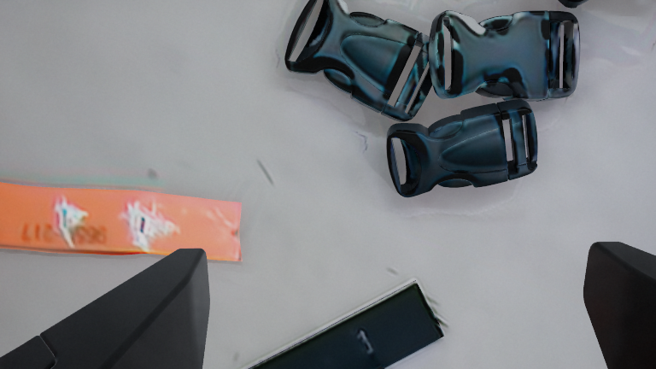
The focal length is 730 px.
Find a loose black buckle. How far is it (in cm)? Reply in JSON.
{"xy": [350, 61], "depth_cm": 22.5}
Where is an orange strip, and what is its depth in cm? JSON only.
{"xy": [122, 224], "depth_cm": 23.5}
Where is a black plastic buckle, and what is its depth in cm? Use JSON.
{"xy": [434, 156], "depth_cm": 22.1}
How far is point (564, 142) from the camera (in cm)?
23.8
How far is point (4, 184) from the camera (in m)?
0.234
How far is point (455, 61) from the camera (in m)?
0.219
